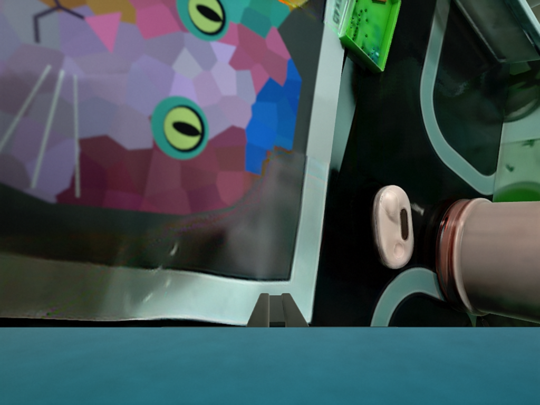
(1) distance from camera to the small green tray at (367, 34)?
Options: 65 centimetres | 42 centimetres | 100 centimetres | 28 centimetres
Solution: 28 centimetres
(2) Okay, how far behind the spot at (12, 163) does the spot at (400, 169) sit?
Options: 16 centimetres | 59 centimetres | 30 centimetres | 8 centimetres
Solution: 16 centimetres
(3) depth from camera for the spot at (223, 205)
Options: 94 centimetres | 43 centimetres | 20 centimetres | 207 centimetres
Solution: 20 centimetres
